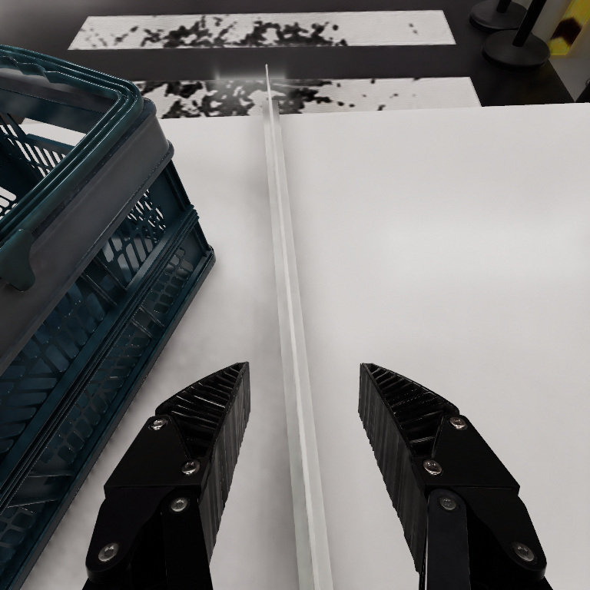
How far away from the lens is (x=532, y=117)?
414mm

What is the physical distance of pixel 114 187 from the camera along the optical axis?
0.180 m

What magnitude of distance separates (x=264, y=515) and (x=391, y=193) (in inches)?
12.60

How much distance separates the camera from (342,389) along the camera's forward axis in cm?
26.4

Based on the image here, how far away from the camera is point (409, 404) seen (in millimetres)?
121

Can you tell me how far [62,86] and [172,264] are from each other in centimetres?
12.9

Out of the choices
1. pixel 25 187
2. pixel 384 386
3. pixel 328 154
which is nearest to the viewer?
pixel 384 386

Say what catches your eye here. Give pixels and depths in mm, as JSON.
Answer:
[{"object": "divider strip", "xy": [320, 579], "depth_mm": 207}, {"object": "dark crate", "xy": [72, 392], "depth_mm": 196}]

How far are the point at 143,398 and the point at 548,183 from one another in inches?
18.01

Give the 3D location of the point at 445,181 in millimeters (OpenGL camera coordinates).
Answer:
(167, 126, -367)

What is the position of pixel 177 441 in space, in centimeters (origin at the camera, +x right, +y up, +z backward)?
(-3.5, -4.4, -9.9)

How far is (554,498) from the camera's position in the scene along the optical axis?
0.226 metres

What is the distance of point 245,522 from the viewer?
0.224m

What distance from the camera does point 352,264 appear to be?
1.046 feet

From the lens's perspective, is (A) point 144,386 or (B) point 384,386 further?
(A) point 144,386

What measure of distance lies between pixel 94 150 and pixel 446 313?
0.280 metres

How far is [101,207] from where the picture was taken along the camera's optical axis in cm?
17.5

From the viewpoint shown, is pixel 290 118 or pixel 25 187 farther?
pixel 290 118
